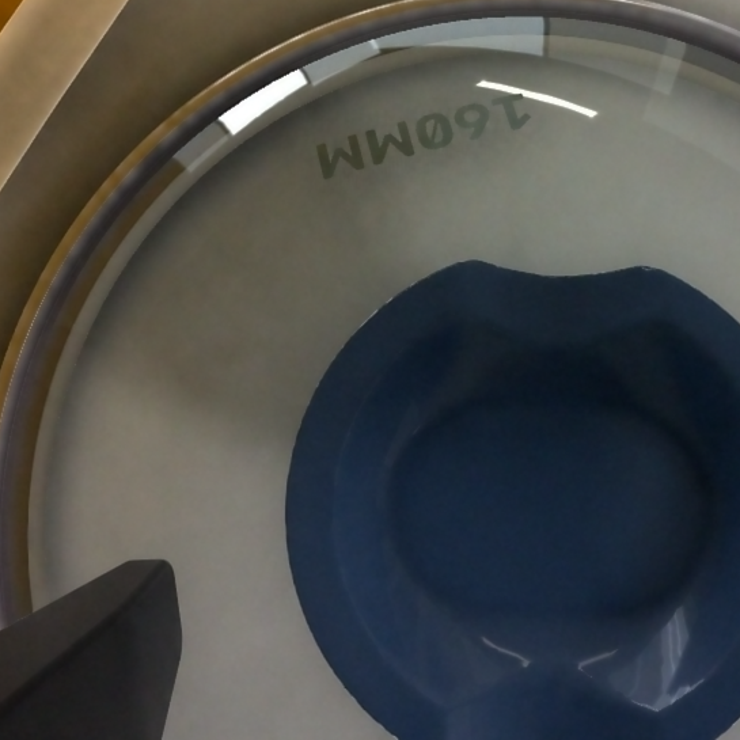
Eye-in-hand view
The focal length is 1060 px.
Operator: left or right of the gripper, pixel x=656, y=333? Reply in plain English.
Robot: Right, as far as I can tell.
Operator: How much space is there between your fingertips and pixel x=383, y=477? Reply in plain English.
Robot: Close to 3.1 cm.
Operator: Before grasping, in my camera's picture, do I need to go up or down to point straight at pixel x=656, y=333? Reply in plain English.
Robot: Up, in its own frame.
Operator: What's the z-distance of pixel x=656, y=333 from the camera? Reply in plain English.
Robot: That's 12.5 cm.
